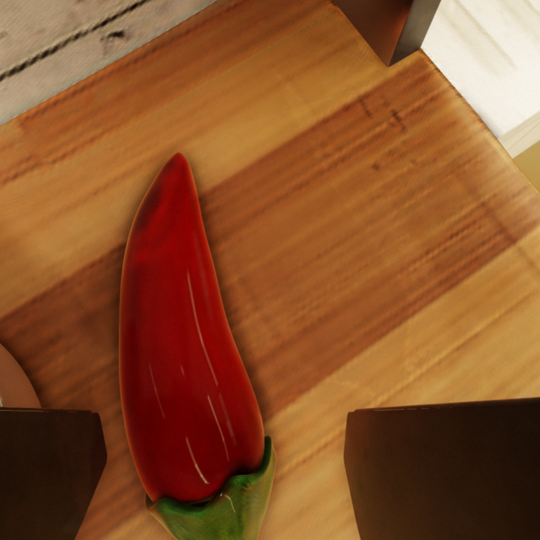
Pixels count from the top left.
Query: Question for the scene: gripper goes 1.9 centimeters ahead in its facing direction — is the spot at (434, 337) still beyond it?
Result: Yes
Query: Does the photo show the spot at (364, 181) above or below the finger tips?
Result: Above
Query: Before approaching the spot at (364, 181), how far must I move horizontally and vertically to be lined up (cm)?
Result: 3.5 centimeters to the right, 3.3 centimeters up
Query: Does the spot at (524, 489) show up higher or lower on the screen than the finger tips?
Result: Lower
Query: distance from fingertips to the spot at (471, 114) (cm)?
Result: Approximately 11.2 centimeters
